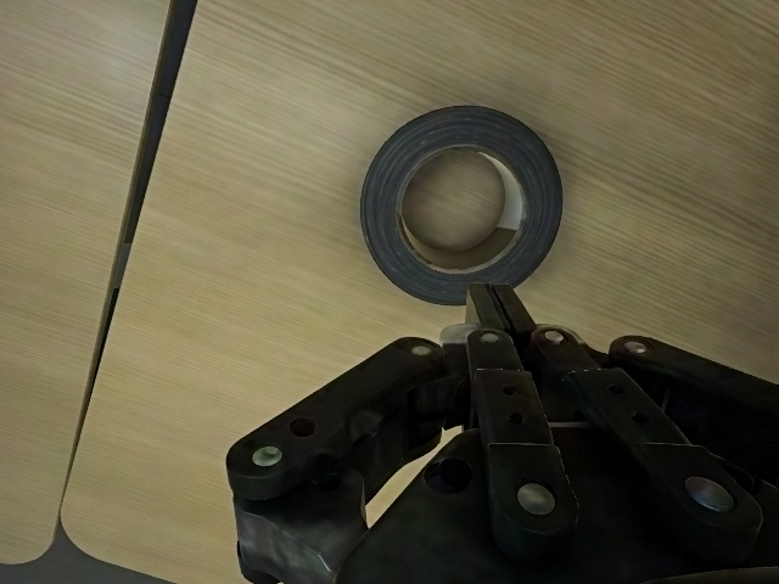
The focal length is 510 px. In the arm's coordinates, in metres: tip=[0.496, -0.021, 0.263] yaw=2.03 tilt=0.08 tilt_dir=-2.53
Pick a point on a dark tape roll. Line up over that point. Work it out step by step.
Dark tape roll: at (410, 151)
Where the gripper would land: (434, 209)
Offset right in the picture ~ -0.020 m
Offset up in the picture ~ 0.043 m
Picture right, in the arm's axes = (cos(yaw), sin(yaw)) = (cos(2.03), sin(2.03)) = (-0.443, 0.896)
Picture up, in the arm's axes = (-sin(yaw), cos(yaw)) = (-0.896, -0.443)
Move = offset right * picture right + offset up * picture up = -0.020 * (-0.443, 0.896) + 0.043 * (-0.896, -0.443) = (-0.030, -0.037) m
Target = tip + move = (0.496, -0.021) + (-0.030, -0.037) = (0.466, -0.058) m
Length of the move = sqrt((-0.030)**2 + (-0.037)**2) = 0.048 m
Lined up already (within 0.02 m)? 0.048 >= 0.02, so no
